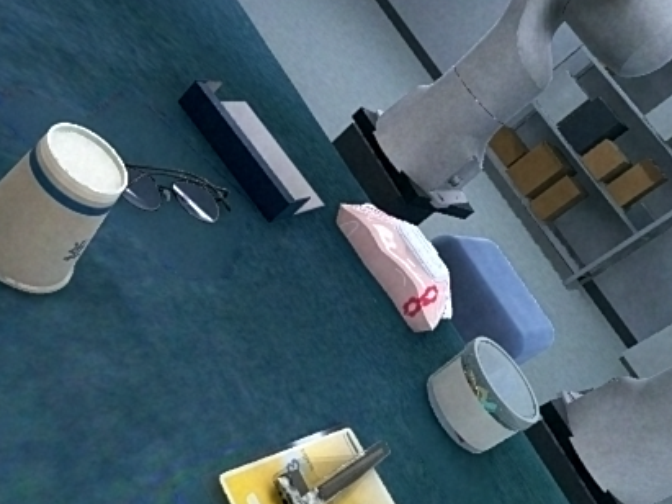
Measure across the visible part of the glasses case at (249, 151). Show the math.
Physical size ≈ 16.3 cm
Opposite edges: (194, 80), (297, 214)
Apparent size = √((297 − 194)² + (214 − 80)²) = 169 px
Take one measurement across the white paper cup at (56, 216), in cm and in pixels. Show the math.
Physical size ≈ 6.1 cm
Opposite edges: (9, 170), (86, 246)
Apparent size = √((86 − 9)² + (246 − 170)²) = 108 px
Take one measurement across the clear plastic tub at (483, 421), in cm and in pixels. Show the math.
Physical size ≈ 8.9 cm
Opposite edges: (439, 368), (492, 446)
Apparent size = √((492 − 439)² + (446 − 368)²) = 94 px
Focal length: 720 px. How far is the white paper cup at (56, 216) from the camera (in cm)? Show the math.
Distance from the camera = focal length × physical size / apparent size = 720 × 6.1 / 108 = 40.7 cm
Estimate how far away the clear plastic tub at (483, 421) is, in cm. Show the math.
Distance from the camera = focal length × physical size / apparent size = 720 × 8.9 / 94 = 68.2 cm
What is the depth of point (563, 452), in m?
0.890
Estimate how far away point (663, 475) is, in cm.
84.7
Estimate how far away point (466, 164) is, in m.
1.030
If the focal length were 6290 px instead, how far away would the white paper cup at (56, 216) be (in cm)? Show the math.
Distance from the camera = focal length × physical size / apparent size = 6290 × 6.1 / 108 = 355.3 cm
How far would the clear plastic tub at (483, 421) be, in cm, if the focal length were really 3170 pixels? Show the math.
Distance from the camera = focal length × physical size / apparent size = 3170 × 8.9 / 94 = 300.1 cm
